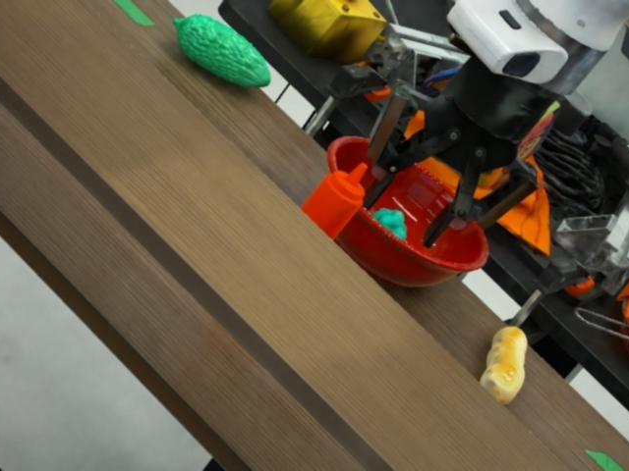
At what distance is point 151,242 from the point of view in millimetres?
1148

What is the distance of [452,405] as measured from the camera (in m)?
1.188

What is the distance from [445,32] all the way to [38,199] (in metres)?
0.857

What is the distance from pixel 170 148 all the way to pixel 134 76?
7.4 cm

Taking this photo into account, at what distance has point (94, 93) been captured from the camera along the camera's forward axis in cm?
123.0

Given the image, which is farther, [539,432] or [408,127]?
[408,127]

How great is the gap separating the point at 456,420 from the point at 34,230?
334 mm

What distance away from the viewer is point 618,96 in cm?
193.2

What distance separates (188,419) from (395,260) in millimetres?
321

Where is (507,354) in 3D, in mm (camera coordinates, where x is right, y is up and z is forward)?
(154, -95, 1542)

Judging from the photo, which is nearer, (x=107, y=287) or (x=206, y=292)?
(x=206, y=292)

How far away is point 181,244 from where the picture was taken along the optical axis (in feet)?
3.772

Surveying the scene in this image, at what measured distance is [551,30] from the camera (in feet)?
4.746

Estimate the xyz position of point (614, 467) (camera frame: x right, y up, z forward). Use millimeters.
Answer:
(242, -188, 1558)

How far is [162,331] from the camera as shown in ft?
4.323

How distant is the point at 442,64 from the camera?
1.901 metres

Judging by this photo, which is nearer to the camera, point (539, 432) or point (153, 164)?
point (153, 164)
